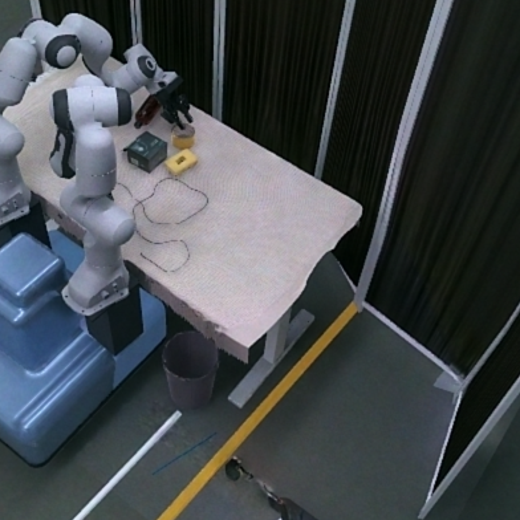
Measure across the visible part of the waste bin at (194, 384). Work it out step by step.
Actual size ≈ 20.4 cm
Edge pixels: (163, 363), (214, 376)
Size in pixels = √((214 − 163)² + (376 − 363)²) = 53 px
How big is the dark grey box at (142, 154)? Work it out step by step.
Actual size ≈ 13.7 cm
Edge pixels: (133, 164), (159, 138)
Size in pixels = √((159 − 133)² + (164 − 138)²) = 37 px
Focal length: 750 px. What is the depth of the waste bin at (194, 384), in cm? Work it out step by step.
Distance = focal length × actual size / size in pixels = 750 × 20.4 / 53 = 288.7 cm
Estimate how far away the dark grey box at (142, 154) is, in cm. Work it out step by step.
Distance = focal length × actual size / size in pixels = 750 × 13.7 / 37 = 277.7 cm
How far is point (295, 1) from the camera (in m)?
2.702
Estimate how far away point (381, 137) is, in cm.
262.5
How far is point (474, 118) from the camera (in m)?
2.223
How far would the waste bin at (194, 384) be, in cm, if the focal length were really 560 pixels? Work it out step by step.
Distance = focal length × actual size / size in pixels = 560 × 20.4 / 53 = 215.5 cm
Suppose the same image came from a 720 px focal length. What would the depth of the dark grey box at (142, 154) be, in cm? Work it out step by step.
Distance = focal length × actual size / size in pixels = 720 × 13.7 / 37 = 266.6 cm
